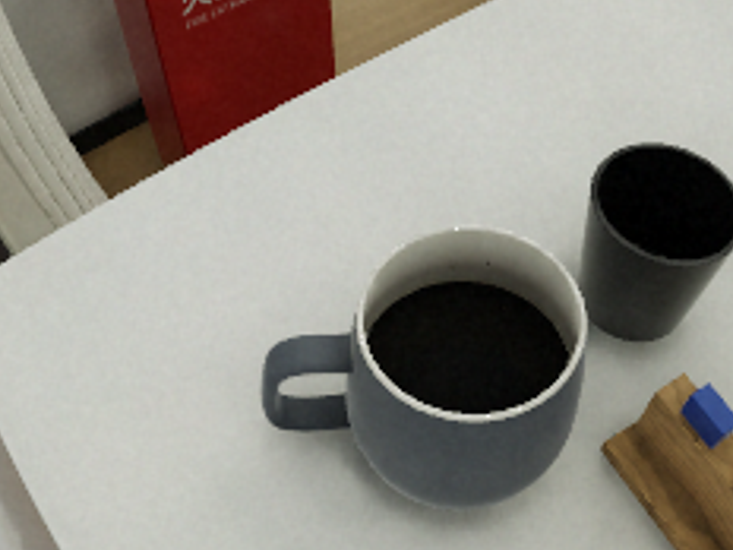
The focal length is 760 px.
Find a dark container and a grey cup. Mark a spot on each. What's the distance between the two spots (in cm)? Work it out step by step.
Dark container: pixel (642, 226), depth ~ 37.2 cm
Grey cup: pixel (453, 421), depth ~ 23.1 cm
Difference in the image plane ~ 11.2 cm
Depth difference = 37.2 - 23.1 = 14.1 cm
Distance = sqrt(difference in the image plane**2 + depth difference**2) = sqrt(11.2**2 + 14.1**2) = 18.0 cm
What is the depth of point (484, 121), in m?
0.446
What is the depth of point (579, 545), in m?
0.285
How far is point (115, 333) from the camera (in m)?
0.341
